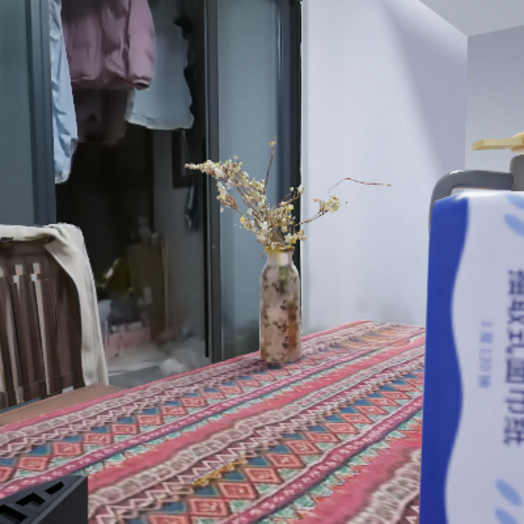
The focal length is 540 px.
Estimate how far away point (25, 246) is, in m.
1.54
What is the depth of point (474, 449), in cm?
23.8
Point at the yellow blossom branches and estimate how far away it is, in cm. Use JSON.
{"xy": [215, 169], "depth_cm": 83.1}
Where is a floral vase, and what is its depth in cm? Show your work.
Position in the image: (274, 309)
Opposite edges: (261, 304), (299, 304)
Size in pixels = 299 − 261 = 38 px
True size ≈ 6.4 cm
Depth = focal length × true size ÷ size in pixels = 540 × 6.4 ÷ 38 = 90.9 cm
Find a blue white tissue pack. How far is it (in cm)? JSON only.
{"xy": [489, 404], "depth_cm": 23.9}
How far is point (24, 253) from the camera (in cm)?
153.4
